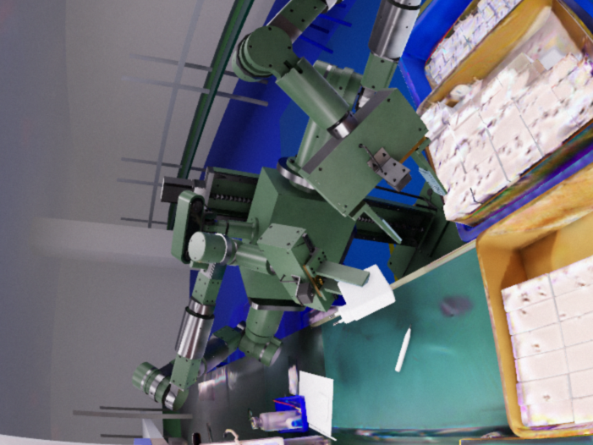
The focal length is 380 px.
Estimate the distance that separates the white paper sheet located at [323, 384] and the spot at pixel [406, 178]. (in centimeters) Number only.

69.2

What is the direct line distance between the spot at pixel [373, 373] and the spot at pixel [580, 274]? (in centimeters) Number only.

52.5

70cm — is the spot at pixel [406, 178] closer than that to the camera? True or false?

True.

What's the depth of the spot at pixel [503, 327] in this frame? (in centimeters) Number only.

39.5

